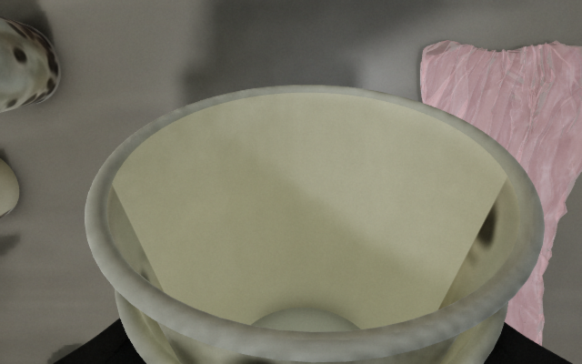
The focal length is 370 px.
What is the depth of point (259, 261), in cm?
12.6
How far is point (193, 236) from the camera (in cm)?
10.0
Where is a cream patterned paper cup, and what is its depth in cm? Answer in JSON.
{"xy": [264, 174], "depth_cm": 11.0}
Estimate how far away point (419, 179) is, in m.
0.095
